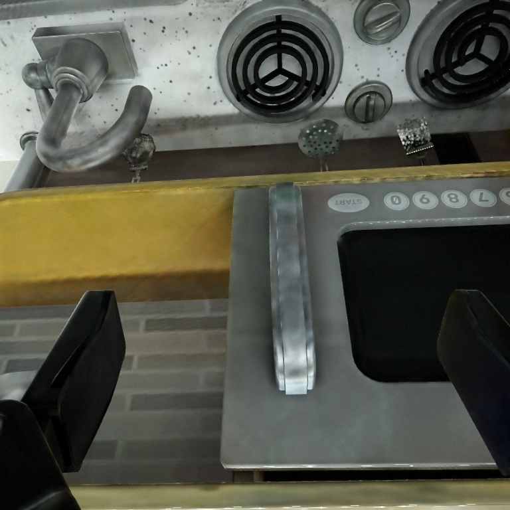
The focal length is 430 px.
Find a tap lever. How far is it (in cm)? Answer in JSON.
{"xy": [42, 84], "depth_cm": 42.4}
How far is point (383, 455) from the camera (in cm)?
17.0
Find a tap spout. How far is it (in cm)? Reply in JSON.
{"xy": [133, 122], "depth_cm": 32.7}
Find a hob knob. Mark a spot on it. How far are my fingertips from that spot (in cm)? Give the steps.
Where the fingertips would meet: pixel (281, 287), depth ≈ 12.4 cm
Hob knob: pixel (386, 12), depth ≈ 40.8 cm
Ahead = object depth − fingertip depth = 40.8 − 12.4 = 28.4 cm
Right of the fingertips ≈ 11.8 cm
Down from the fingertips ≈ -24.1 cm
Distance = √(ahead² + right² + down²) = √(28.4² + 11.8² + (-24.1)²) = 39.1 cm
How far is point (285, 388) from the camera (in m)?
0.182
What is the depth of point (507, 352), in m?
0.086
